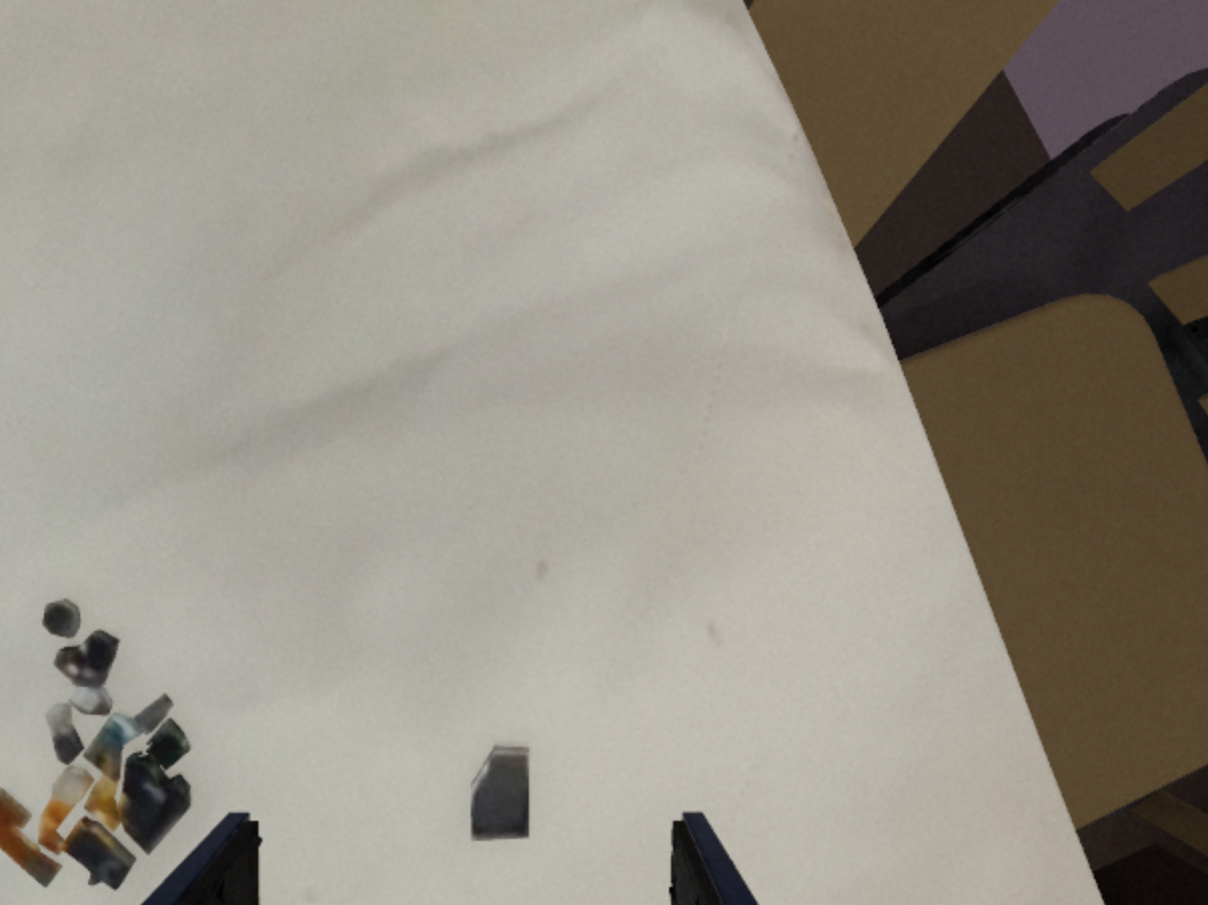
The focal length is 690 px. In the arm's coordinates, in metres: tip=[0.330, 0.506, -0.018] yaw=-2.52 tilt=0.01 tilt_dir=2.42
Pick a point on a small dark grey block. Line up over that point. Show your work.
Small dark grey block: at (491, 783)
Going straight down, the gripper lands at: (487, 730)
Error right in the picture ≈ 0.001 m
Error up in the picture ≈ -0.013 m
Picture right, in the arm's axes = (cos(yaw), sin(yaw)) = (cos(-2.52), sin(-2.52)) = (-0.813, -0.582)
Picture up, in the arm's axes = (-sin(yaw), cos(yaw)) = (0.582, -0.813)
Move = error right × picture right + error up × picture up = 0.001 × (-0.813, -0.582) + (-0.013) × (0.582, -0.813) = (-0.008, 0.010) m
Goal = tip + move = (0.330, 0.506) + (-0.008, 0.010) = (0.322, 0.516) m
Distance to move = √((-0.008)² + 0.010²) = 0.013 m
Lined up to begin with (within 0.02 m)? 0.013 < 0.02, so yes
